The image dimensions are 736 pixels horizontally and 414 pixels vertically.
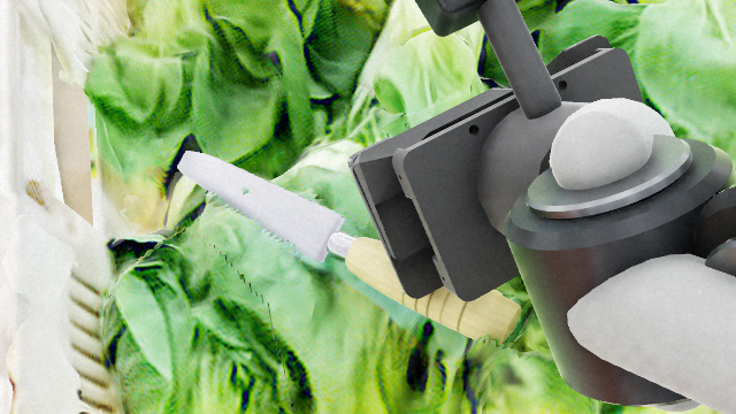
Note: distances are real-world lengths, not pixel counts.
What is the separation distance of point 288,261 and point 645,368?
22.7 centimetres

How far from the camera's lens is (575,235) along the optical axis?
7.01 inches

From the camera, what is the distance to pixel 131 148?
43.5 cm

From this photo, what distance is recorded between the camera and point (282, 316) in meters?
0.351

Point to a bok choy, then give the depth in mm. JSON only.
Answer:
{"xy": [191, 335], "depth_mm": 356}

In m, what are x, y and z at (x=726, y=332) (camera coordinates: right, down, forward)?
(0.067, 0.023, 0.144)

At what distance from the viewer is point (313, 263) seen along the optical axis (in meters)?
0.376

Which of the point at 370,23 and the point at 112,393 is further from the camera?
the point at 370,23

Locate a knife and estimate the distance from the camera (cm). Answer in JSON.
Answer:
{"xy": [443, 308], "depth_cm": 33.9}

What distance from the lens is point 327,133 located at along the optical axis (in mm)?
473

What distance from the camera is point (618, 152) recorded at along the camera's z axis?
0.602 ft

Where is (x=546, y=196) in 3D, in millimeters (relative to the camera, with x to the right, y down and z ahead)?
(45, -3, 195)

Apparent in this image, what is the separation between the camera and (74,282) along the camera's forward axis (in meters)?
0.342

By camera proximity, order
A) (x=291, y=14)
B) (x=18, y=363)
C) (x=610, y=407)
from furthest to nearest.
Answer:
(x=291, y=14), (x=610, y=407), (x=18, y=363)

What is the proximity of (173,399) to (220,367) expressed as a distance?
0.027 metres

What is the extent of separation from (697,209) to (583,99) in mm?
137

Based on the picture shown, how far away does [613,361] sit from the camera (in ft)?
0.593

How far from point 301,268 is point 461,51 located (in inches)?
6.15
